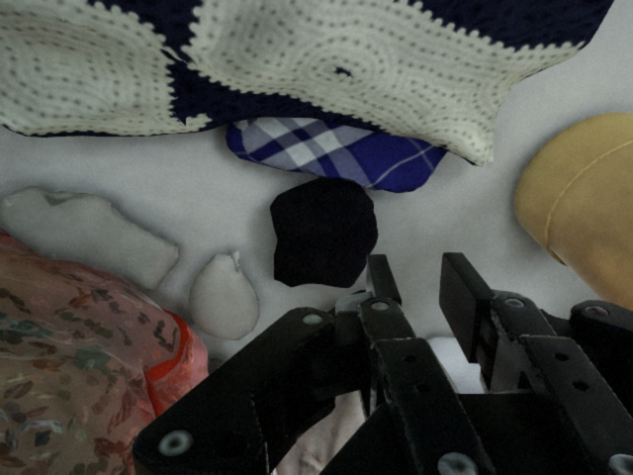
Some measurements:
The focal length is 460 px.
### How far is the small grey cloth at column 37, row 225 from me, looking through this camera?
258 millimetres

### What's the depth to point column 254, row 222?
304 millimetres

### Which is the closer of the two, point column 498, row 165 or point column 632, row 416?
point column 632, row 416

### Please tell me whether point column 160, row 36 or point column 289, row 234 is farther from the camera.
point column 289, row 234

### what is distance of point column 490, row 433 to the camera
83 millimetres

